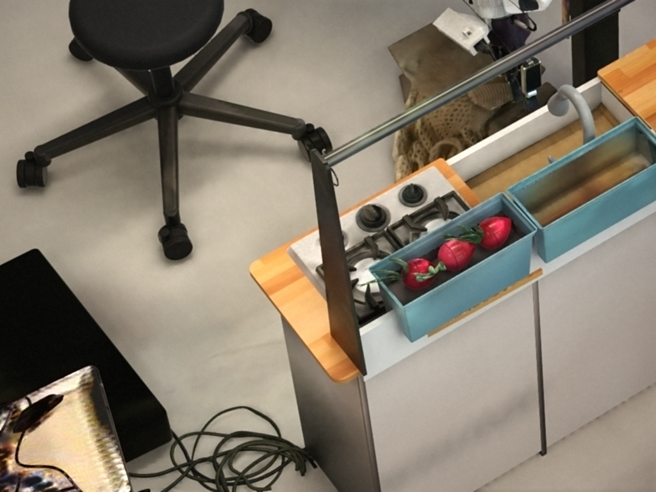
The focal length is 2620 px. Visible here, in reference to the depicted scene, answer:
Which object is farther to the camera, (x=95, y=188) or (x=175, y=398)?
(x=95, y=188)

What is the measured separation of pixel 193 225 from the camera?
517.9cm

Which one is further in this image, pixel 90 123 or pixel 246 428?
pixel 90 123

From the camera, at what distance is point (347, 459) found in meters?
4.595

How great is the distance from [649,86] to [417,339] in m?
0.682

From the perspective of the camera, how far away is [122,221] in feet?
17.064

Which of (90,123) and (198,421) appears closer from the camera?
(198,421)

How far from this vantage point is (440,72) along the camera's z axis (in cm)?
523.6

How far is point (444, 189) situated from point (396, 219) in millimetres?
101

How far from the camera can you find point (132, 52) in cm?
492.5

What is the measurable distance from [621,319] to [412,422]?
1.440ft

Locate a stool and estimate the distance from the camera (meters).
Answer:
[179,25], 4.949 meters

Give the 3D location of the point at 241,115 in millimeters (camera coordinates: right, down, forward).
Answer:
(-172, -258, 5203)

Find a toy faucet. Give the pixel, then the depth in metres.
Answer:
[562, 101], 4.324 metres

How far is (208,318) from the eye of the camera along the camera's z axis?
5.039 meters

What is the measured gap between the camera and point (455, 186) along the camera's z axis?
445.0 cm

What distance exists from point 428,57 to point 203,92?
47.9 cm

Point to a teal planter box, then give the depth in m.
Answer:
(580,211), 4.213 m

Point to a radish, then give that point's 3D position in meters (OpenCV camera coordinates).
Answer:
(410, 268), at (0.130, 0.036, 4.154)

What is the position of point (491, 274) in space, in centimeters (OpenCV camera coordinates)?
(26.1, 4.6, 419.6)

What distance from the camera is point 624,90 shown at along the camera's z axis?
4543mm

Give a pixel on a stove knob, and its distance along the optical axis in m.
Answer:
(377, 214), 4.382 m
